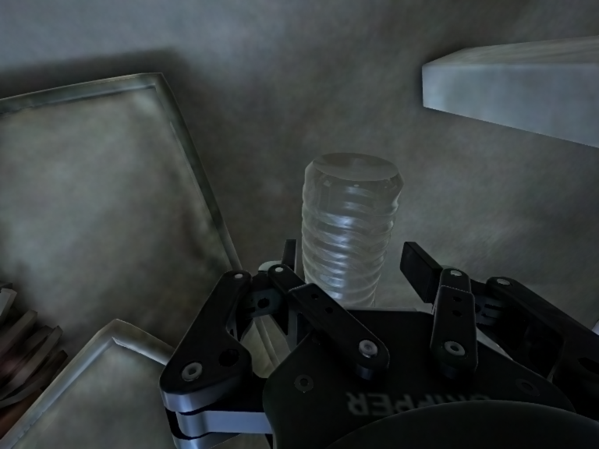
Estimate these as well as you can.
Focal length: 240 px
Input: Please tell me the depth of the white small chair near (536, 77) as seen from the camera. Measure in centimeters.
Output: 9.2cm.
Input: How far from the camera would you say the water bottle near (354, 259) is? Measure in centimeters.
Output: 14.2cm.
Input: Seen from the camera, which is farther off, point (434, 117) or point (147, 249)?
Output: Point (434, 117).
